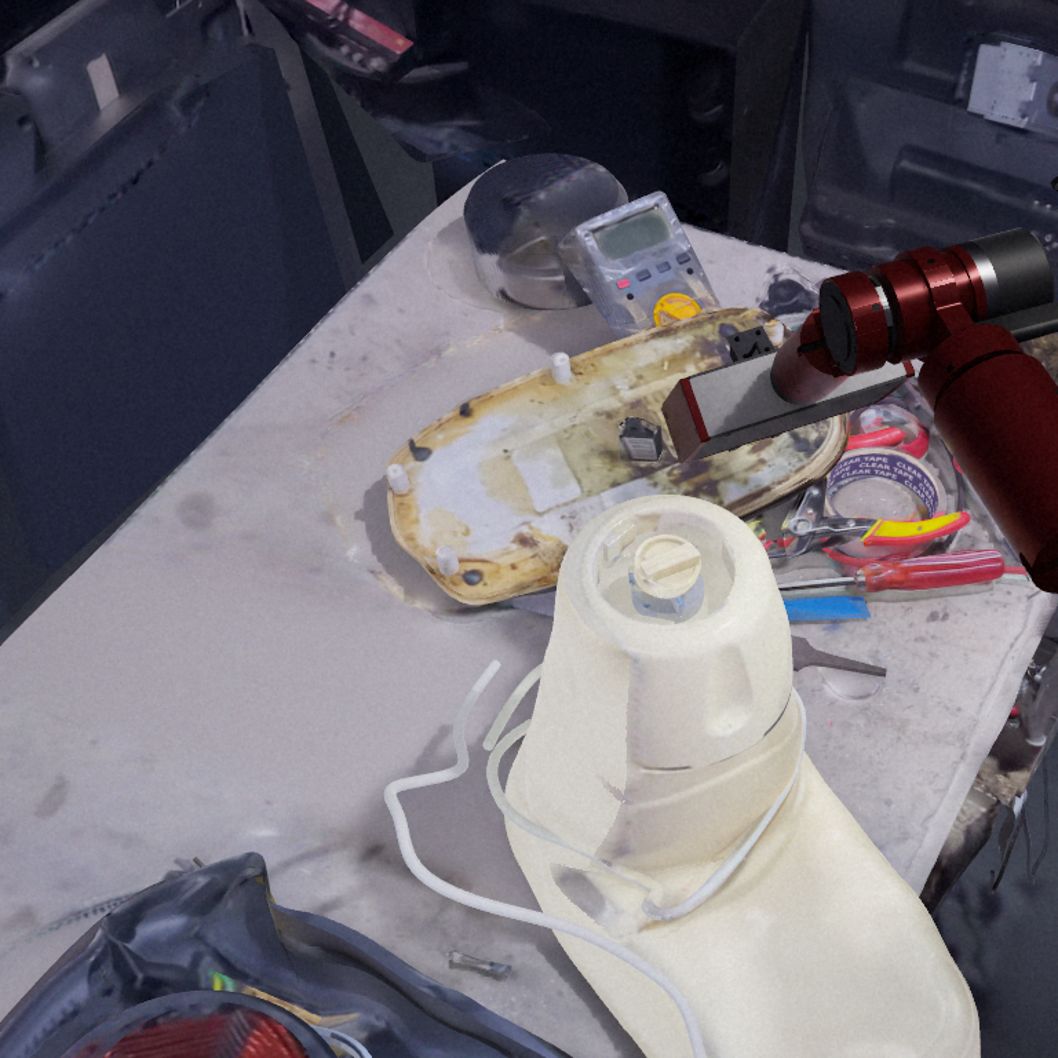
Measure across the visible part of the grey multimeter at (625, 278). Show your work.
True size ≈ 9.8 cm
Opposite edges: (589, 297), (691, 246)
Size in pixels = √((691 − 589)² + (297 − 246)²) = 114 px
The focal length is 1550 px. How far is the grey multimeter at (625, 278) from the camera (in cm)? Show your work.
Distance from the camera = focal length × true size ÷ size in pixels = 1550 × 9.8 ÷ 114 = 133.2 cm
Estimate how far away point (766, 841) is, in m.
0.970
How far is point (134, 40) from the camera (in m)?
2.223
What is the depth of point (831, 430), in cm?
121.9
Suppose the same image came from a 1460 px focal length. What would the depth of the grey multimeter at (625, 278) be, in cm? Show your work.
Distance from the camera = focal length × true size ÷ size in pixels = 1460 × 9.8 ÷ 114 = 125.5 cm
